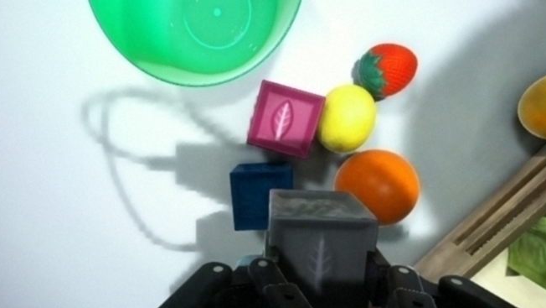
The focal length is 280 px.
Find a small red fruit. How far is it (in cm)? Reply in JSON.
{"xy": [388, 75], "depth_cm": 23.6}
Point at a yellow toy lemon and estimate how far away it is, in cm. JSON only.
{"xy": [344, 133], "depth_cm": 23.6}
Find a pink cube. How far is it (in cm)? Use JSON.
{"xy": [293, 117], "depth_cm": 23.7}
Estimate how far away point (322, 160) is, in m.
0.29
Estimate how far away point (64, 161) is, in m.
0.31
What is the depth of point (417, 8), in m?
0.26
